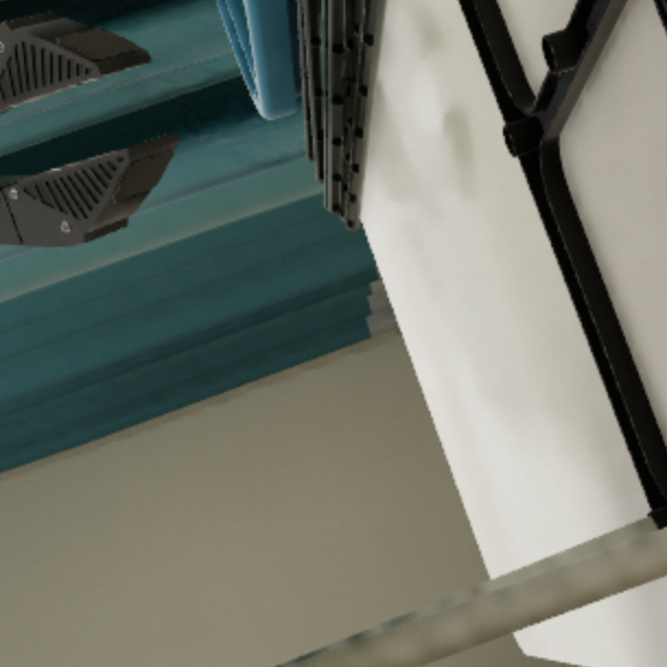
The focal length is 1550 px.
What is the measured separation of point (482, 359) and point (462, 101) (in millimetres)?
204

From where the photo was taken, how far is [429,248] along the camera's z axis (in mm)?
834

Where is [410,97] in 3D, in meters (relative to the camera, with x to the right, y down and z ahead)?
(0.036, -0.111, 0.731)

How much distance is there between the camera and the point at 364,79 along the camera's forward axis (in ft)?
2.678

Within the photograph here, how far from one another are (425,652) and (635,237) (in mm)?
175

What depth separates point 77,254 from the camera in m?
2.114

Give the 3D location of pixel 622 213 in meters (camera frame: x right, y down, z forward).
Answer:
(0.082, -0.034, 0.437)

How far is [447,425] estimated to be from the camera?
40.54 inches

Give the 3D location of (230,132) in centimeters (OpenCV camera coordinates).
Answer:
(-12.2, -24.0, 185.9)

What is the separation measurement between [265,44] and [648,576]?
68.7cm

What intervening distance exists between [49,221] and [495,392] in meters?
0.267

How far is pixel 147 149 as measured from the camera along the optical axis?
1.884ft

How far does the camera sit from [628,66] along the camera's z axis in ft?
1.267

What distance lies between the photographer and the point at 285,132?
186.7 cm

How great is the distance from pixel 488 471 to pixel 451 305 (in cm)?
12.7

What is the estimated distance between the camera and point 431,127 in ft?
2.297

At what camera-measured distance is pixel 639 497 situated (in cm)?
53.6
